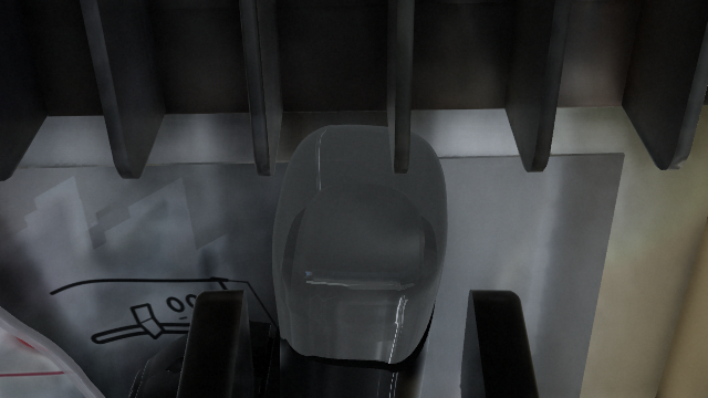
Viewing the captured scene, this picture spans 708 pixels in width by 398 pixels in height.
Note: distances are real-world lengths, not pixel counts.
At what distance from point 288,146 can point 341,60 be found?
3.0 centimetres

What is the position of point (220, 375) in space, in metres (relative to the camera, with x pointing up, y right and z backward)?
(-0.022, -0.017, -0.107)

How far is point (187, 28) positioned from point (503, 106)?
0.147 feet

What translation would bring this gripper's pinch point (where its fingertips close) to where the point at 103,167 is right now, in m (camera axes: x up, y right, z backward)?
(0.026, -0.043, -0.013)

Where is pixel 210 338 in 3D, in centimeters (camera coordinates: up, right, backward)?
(-1.9, -1.9, -11.2)

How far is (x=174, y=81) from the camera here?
0.381 ft

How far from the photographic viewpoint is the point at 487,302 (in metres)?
0.118

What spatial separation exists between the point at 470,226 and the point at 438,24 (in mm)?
48

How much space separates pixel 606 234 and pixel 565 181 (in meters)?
0.015

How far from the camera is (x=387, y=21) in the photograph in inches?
4.38

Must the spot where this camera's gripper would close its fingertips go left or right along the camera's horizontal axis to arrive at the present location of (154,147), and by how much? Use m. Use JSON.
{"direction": "left", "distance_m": 0.034}

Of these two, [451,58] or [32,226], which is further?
[32,226]

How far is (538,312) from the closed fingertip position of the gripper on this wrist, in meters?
0.047

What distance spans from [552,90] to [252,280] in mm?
79

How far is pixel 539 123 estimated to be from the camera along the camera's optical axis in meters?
0.097

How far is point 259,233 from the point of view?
0.492ft

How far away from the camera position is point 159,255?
15.3 cm

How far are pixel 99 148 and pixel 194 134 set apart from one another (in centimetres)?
1.6

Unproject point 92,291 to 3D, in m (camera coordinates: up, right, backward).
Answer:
(-0.017, -0.049, -0.158)

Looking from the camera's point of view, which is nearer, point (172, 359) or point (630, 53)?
point (630, 53)

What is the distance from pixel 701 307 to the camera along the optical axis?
0.153 metres

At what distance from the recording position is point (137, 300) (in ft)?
0.521

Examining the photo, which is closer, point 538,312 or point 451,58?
point 451,58

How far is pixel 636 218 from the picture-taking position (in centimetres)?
15.0

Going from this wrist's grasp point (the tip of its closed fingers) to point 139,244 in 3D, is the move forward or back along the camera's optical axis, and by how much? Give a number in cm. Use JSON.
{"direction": "forward", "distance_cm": 2.2}
